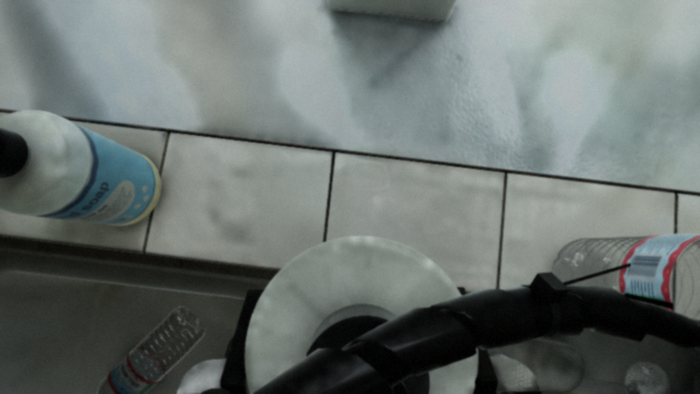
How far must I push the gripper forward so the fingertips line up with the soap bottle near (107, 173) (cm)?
Roughly 13.9 cm.

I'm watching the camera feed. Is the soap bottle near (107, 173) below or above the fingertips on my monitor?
In the image, the soap bottle near (107, 173) is above the fingertips.

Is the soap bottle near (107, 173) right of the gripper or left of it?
I'm going with left.

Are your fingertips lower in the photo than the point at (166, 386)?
No.

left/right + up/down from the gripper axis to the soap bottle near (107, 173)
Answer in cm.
It's 16.7 cm to the left and 1.6 cm down.

